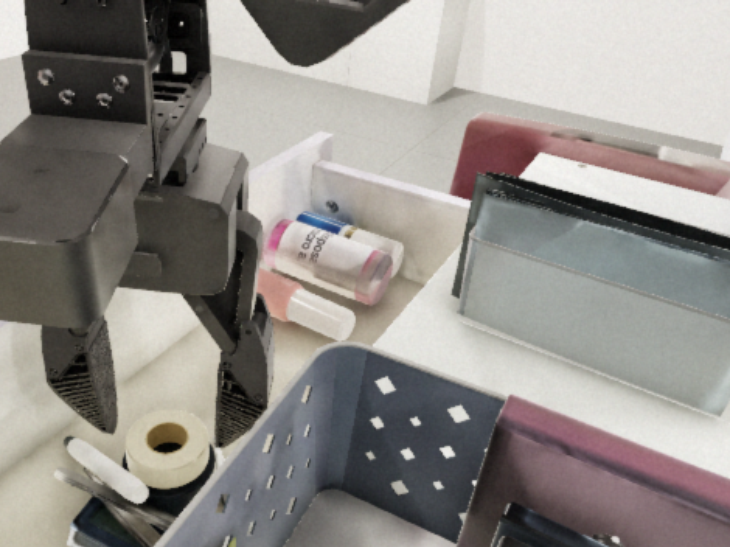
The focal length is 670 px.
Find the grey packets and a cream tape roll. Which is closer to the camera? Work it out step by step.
Grey packets: pixel (569, 244), depth ≈ 29.9 cm
Cream tape roll: pixel (142, 454), depth ≈ 37.2 cm
Comparison: 29.9 < 37.2
Answer: grey packets
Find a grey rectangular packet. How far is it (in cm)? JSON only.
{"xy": [727, 364], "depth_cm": 28.0}
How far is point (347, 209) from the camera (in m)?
0.636
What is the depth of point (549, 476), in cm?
18.1
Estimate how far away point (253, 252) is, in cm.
29.4
